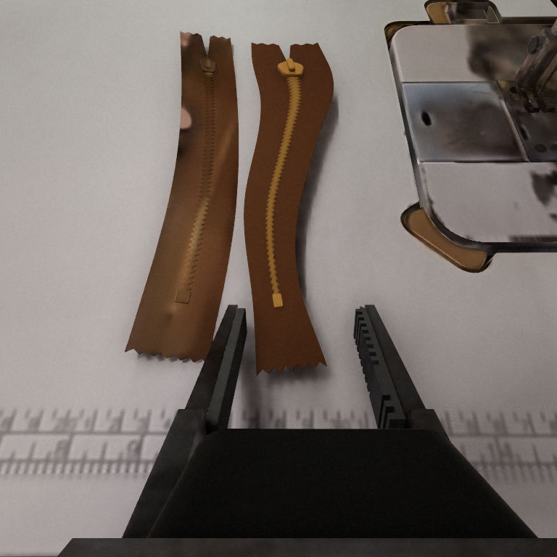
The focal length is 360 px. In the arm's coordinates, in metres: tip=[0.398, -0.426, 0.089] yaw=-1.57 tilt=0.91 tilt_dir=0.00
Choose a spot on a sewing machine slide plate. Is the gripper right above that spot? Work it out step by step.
Sewing machine slide plate: at (458, 108)
Where the gripper would land: (300, 329)
Error right in the image: about 0.091 m
Error up in the image: about 0.131 m
Image right, in the arm's axes = (cos(yaw), sin(yaw)) = (cos(-1.57), sin(-1.57)) = (0.001, -1.000)
Image up, in the arm's axes = (-sin(yaw), cos(yaw)) = (1.000, 0.001)
Move = error right * image right + error up * image up = 0.091 * (0.001, -1.000) + 0.131 * (1.000, 0.001) = (0.131, -0.091) m
New position = tip + move = (0.398, -0.426) + (0.131, -0.091) = (0.529, -0.517) m
Distance to move = sqrt(0.131^2 + (-0.091)^2) = 0.160 m
Lined up (within 0.02 m)? 0.160 >= 0.02, so no
